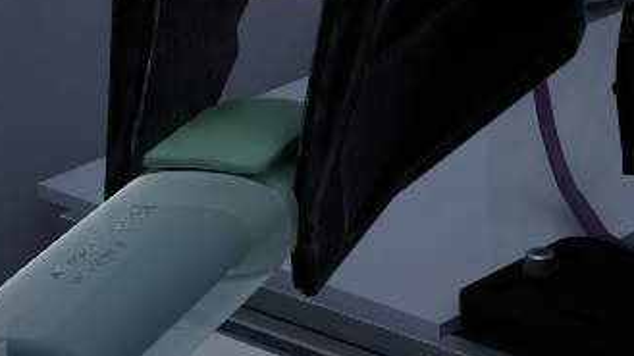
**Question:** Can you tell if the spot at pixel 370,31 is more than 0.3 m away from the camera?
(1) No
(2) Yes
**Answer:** (2) Yes

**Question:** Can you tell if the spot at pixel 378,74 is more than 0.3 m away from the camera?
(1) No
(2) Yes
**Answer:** (2) Yes

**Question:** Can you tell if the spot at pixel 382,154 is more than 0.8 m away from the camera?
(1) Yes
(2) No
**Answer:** (2) No

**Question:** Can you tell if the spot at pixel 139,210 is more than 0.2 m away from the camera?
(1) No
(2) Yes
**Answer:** (2) Yes

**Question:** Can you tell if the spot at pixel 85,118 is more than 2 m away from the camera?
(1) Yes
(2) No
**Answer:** (2) No

